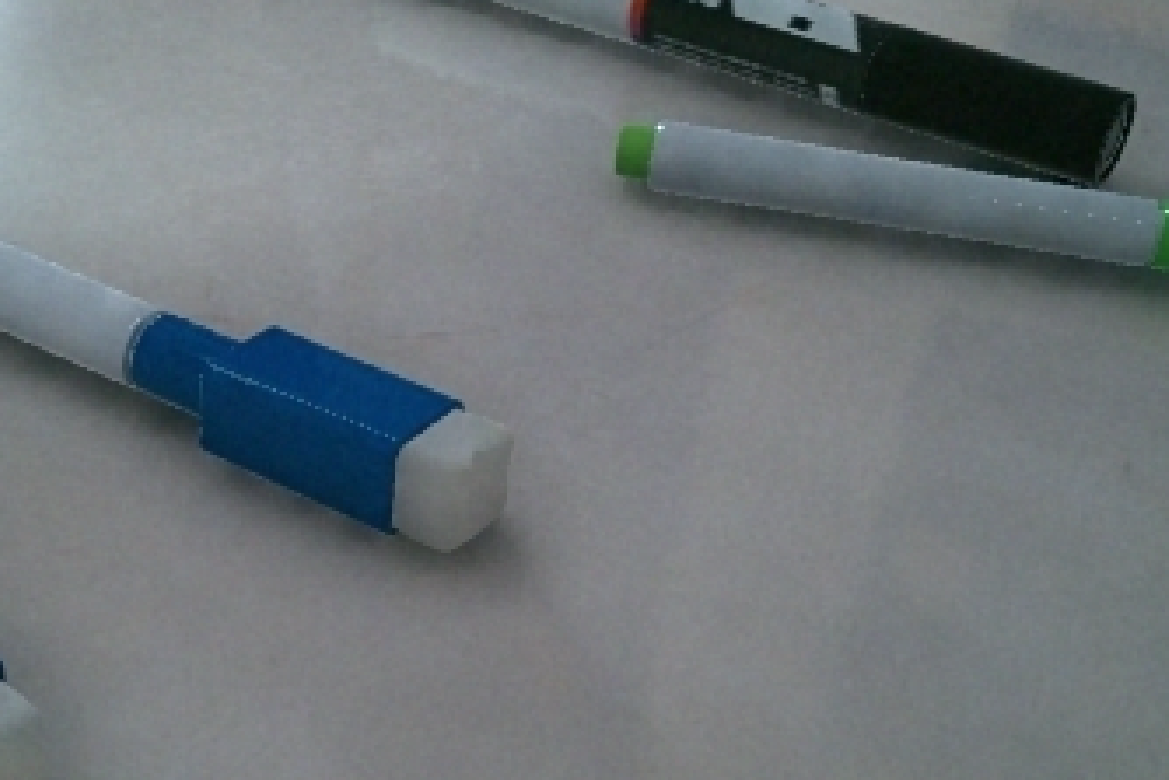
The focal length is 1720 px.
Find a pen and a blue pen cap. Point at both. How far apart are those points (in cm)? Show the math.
Pen: pixel (813, 68), depth ≈ 27.9 cm
Blue pen cap: pixel (421, 480), depth ≈ 16.4 cm
Difference in the image plane ≈ 8.7 cm
Depth difference = 27.9 - 16.4 = 11.5 cm
Straight-line distance = √(difference in the image plane² + depth difference²) = √(8.7² + 11.5²) = 14.4 cm
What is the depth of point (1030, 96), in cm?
26.0
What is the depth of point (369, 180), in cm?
24.6
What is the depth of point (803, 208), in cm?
24.3
